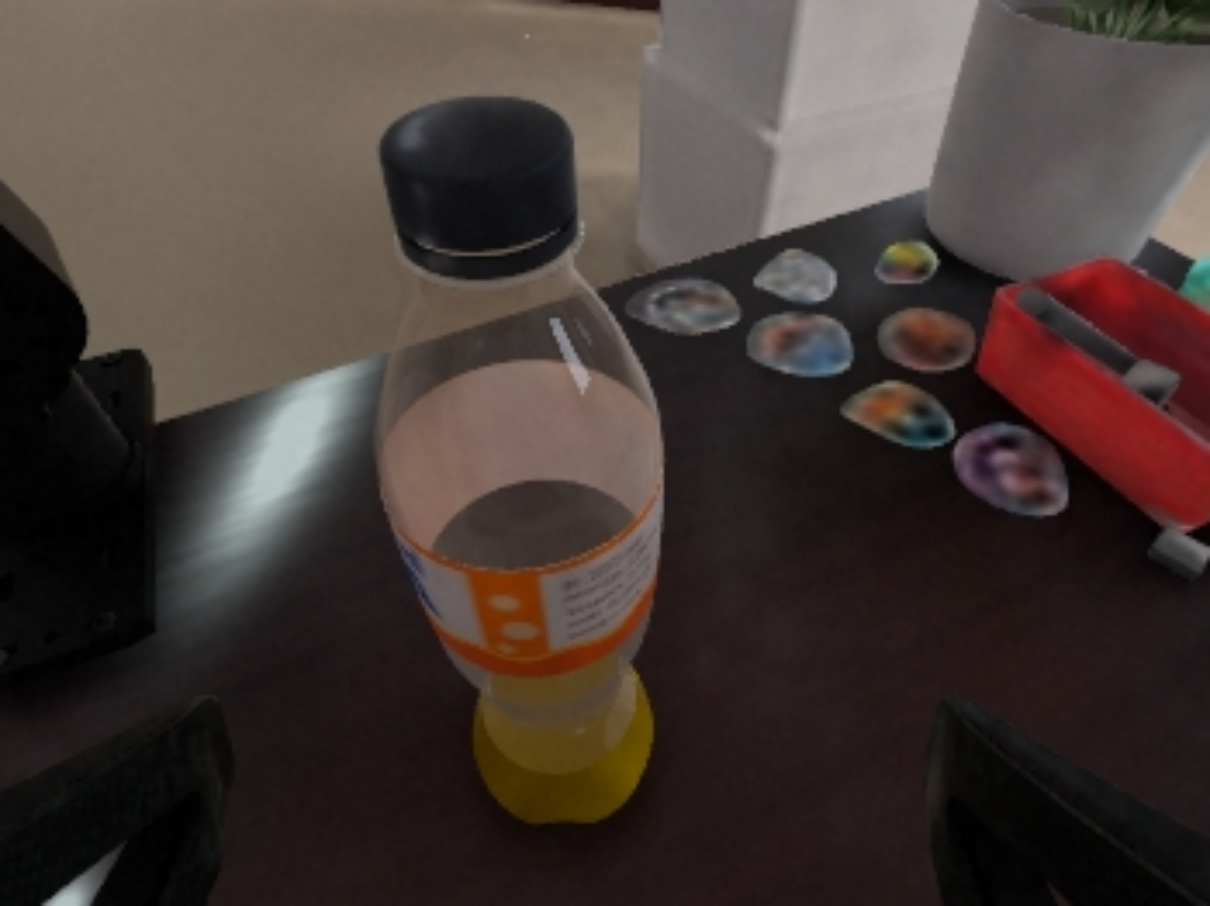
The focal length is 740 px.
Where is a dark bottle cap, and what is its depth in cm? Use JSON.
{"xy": [458, 153], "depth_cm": 10.2}
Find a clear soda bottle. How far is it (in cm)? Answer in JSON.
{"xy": [565, 433], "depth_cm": 12.6}
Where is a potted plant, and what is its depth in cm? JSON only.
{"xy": [1066, 95], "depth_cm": 39.5}
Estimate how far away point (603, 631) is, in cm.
16.4
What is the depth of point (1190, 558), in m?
0.331
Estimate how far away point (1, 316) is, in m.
0.264
